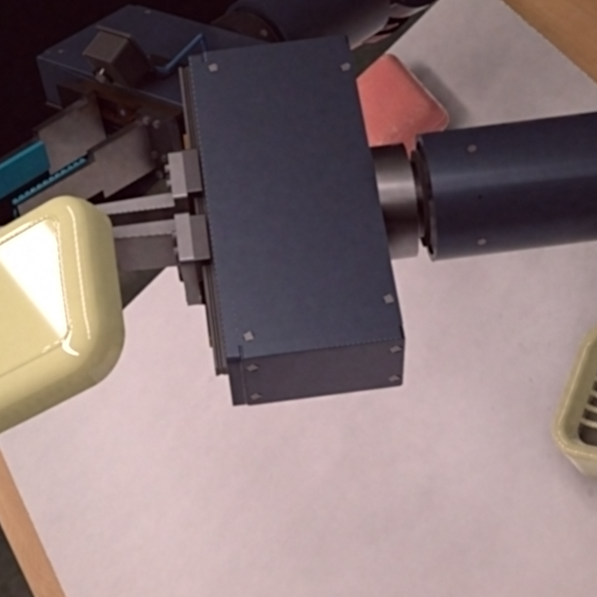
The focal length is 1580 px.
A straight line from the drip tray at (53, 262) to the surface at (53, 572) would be 55.5 centimeters long.
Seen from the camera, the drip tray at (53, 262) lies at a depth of 64.0 centimeters.
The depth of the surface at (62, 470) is 116.2 centimeters.
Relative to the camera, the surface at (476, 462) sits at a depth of 95.5 centimeters.
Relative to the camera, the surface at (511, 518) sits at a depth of 92.3 centimeters.
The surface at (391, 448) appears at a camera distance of 99.6 centimeters.
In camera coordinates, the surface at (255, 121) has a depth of 69.6 centimeters.
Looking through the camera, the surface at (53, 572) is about 114.6 centimeters away.
